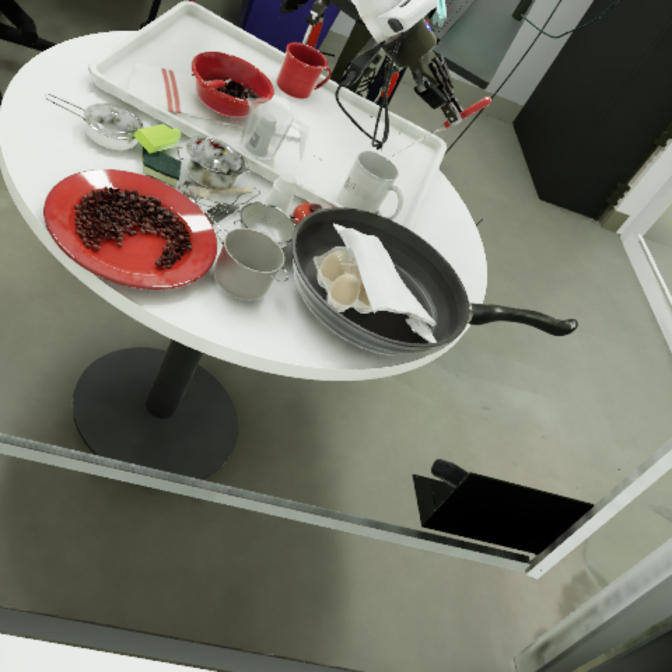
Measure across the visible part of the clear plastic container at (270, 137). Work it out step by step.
Real span: about 10.4 cm
Edges: (271, 159), (279, 102)
Span in pixels = sqrt((279 - 271)^2 + (159 - 102)^2) = 58 px
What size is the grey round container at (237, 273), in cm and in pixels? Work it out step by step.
Real span: about 11.0 cm
Edges: (251, 229), (251, 299)
Span in pixels = 299 - 229 = 70 px
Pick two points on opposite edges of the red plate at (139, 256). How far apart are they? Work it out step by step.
Real span: about 25.8 cm
Edges: (45, 200), (215, 257)
Span in pixels = sqrt((215 - 45)^2 + (257 - 200)^2) = 179 px
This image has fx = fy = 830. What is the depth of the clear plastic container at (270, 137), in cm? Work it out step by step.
Depth = focal length * real span / span in pixels = 830 * 10.4 / 58 = 148.8 cm
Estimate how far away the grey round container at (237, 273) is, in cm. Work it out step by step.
Depth = focal length * real span / span in pixels = 830 * 11.0 / 70 = 130.4 cm
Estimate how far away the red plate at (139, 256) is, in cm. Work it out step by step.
Depth = focal length * real span / span in pixels = 830 * 25.8 / 179 = 119.6 cm
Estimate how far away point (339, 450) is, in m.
2.12
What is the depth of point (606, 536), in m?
2.27
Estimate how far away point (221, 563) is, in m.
1.77
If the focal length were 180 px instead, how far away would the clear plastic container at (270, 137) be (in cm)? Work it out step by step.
Depth = focal length * real span / span in pixels = 180 * 10.4 / 58 = 32.3 cm
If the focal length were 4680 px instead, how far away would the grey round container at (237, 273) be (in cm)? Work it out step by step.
Depth = focal length * real span / span in pixels = 4680 * 11.0 / 70 = 735.4 cm
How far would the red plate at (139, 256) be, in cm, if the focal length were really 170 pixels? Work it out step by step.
Depth = focal length * real span / span in pixels = 170 * 25.8 / 179 = 24.5 cm
